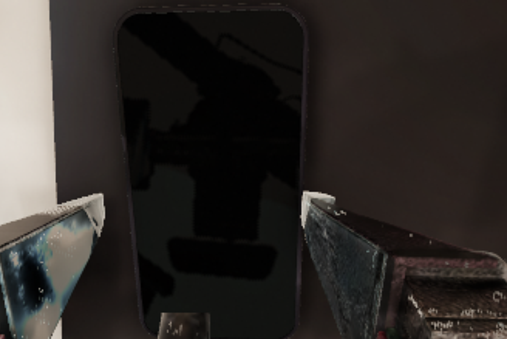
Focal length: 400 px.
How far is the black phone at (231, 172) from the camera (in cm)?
17.9
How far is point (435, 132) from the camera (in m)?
0.18
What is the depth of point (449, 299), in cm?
9.2
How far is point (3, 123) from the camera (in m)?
0.20
